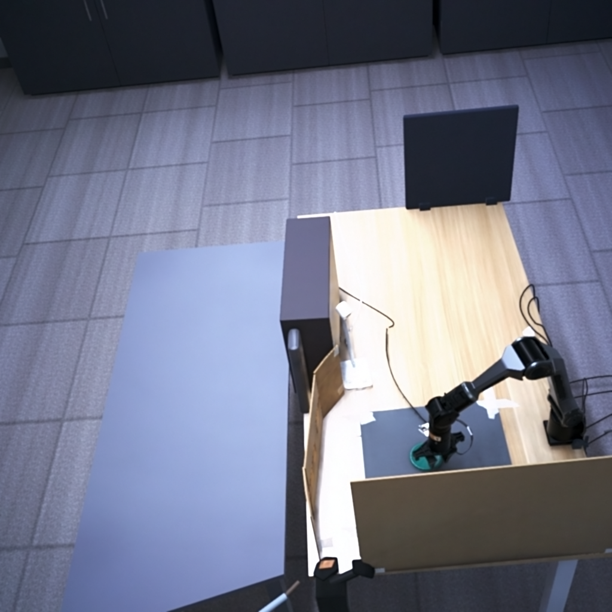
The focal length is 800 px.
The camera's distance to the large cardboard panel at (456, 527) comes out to 1.86 meters.
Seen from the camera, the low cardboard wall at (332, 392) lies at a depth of 2.33 meters.
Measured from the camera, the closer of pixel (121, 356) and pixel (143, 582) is pixel (143, 582).
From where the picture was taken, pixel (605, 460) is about 1.67 meters away.
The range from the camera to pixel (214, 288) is 2.78 meters.
